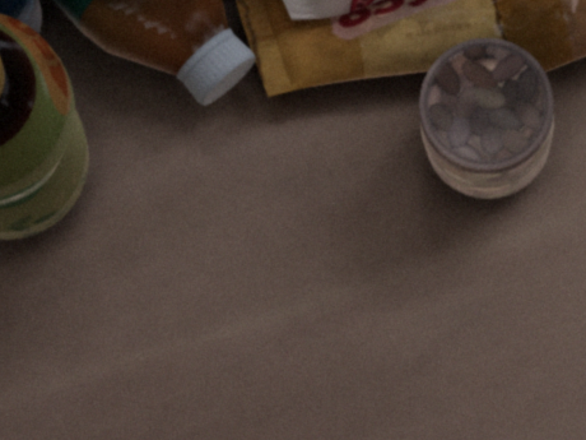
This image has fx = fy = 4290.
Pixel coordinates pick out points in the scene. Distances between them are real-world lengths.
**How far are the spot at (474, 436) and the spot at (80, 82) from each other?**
0.7 feet.

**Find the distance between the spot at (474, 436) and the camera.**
5.7 feet.

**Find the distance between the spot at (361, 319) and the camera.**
5.7 feet.

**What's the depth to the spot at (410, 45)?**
5.6 feet.

